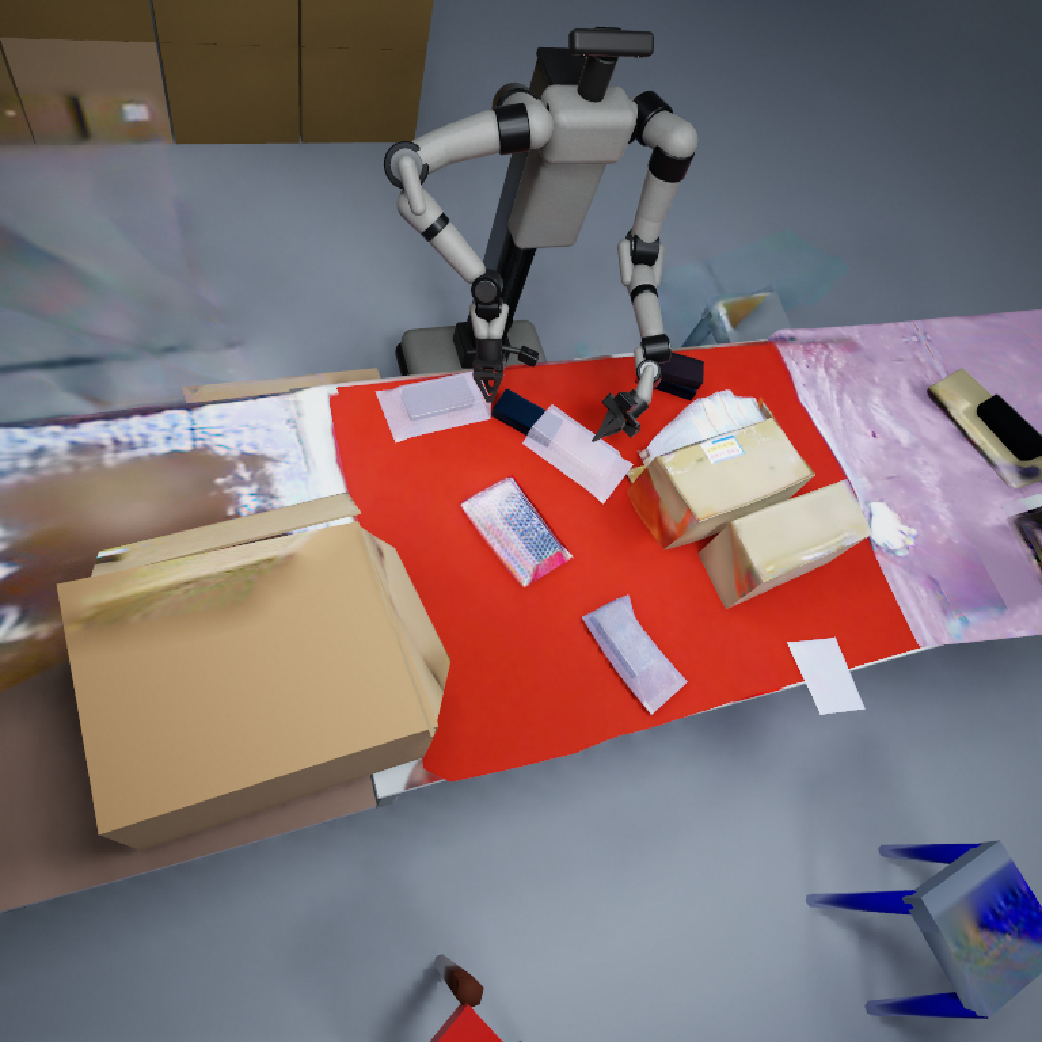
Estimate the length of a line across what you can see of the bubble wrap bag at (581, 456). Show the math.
Actual size: about 23.8 cm
Edge pixels: (536, 422), (618, 483)
Size in the image = sqrt((618 - 536)^2 + (483 - 422)^2) = 102 px
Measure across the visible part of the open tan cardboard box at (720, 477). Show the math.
Actual size: about 38.1 cm
Edge pixels: (641, 520), (789, 440)
Size in the image = sqrt((789 - 641)^2 + (520 - 440)^2) = 168 px
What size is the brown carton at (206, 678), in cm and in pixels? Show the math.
Actual size: about 56.6 cm
Edge pixels: (78, 711), (432, 622)
Size in the image = sqrt((432 - 78)^2 + (711 - 622)^2) = 365 px
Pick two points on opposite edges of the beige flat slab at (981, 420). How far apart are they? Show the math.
Actual size: about 36.9 cm
Edge pixels: (944, 378), (1036, 481)
Size in the image = sqrt((1036 - 944)^2 + (481 - 378)^2) = 138 px
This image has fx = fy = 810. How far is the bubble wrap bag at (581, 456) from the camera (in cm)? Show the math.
Depth = focal length * actual size / size in the image = 810 * 23.8 / 102 = 189.0 cm
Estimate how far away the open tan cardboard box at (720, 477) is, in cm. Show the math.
Depth = focal length * actual size / size in the image = 810 * 38.1 / 168 = 183.7 cm
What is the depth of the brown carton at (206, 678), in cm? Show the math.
Depth = focal length * actual size / size in the image = 810 * 56.6 / 365 = 125.6 cm
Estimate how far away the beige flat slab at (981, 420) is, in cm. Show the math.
Depth = focal length * actual size / size in the image = 810 * 36.9 / 138 = 216.6 cm
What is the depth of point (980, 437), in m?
2.201
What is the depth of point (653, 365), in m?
1.812
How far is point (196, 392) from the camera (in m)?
2.268
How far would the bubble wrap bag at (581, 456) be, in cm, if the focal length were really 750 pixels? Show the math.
Depth = focal length * actual size / size in the image = 750 * 23.8 / 102 = 175.0 cm
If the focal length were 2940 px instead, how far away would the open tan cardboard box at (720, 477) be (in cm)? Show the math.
Depth = focal length * actual size / size in the image = 2940 * 38.1 / 168 = 666.8 cm
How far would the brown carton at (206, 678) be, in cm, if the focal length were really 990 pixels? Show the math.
Depth = focal length * actual size / size in the image = 990 * 56.6 / 365 = 153.5 cm
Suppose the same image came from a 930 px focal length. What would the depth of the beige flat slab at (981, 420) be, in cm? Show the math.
Depth = focal length * actual size / size in the image = 930 * 36.9 / 138 = 248.7 cm
